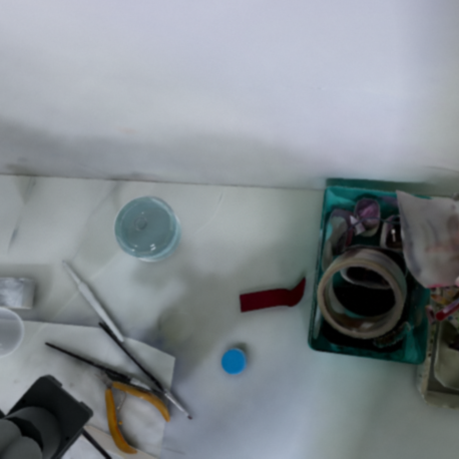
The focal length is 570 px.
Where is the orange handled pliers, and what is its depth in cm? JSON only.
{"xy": [110, 413], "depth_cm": 67.7}
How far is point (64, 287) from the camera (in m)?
0.729
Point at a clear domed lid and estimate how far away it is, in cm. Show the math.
Position in the image: (150, 219)
Edges: (122, 249), (168, 203)
Apparent size = √((168 − 122)² + (249 − 203)²) = 65 px
Actual size ≈ 7.8 cm
Distance = focal length × actual size ÷ apparent size = 570 × 7.8 ÷ 65 = 68.4 cm
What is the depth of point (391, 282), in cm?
60.8
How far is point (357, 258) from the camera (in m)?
0.618
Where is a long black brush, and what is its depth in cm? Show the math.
Position in the image: (124, 349)
Edges: (98, 323), (192, 418)
Apparent size = √((192 − 98)² + (418 − 323)²) = 134 px
Actual size ≈ 16.8 cm
Distance = focal length × actual size ÷ apparent size = 570 × 16.8 ÷ 134 = 71.5 cm
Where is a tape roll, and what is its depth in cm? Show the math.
Position in the image: (373, 329)
Edges: (342, 333), (382, 253)
Apparent size = √((382 − 342)² + (333 − 253)²) = 89 px
Actual size ≈ 10.0 cm
Distance = focal length × actual size ÷ apparent size = 570 × 10.0 ÷ 89 = 64.0 cm
